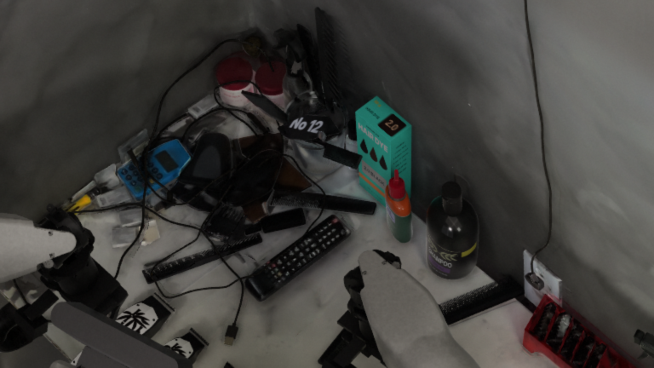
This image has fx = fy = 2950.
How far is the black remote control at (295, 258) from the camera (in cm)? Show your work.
Actual size ~ 17.9 cm
Opposite edges: (250, 293), (343, 223)
Size in the image = sqrt((343 - 250)**2 + (293 - 223)**2) = 116 px
Distance from the camera = focal length * actual size / size in the image = 2950 * 17.9 / 116 = 455.2 cm
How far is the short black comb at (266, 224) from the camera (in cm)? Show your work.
Actual size ~ 9.3 cm
Opposite edges: (244, 230), (304, 215)
Size in the image = sqrt((304 - 244)**2 + (230 - 215)**2) = 62 px
Distance from the camera = focal length * actual size / size in the image = 2950 * 9.3 / 62 = 442.5 cm
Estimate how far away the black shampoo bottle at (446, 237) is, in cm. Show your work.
Actual size ~ 7.9 cm
Opposite edges: (426, 237), (478, 237)
Size in the image = 478 - 426 = 52 px
Distance from the camera = focal length * actual size / size in the image = 2950 * 7.9 / 52 = 448.2 cm
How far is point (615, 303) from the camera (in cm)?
411.7
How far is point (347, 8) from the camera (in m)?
4.230
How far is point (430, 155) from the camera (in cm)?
431.6
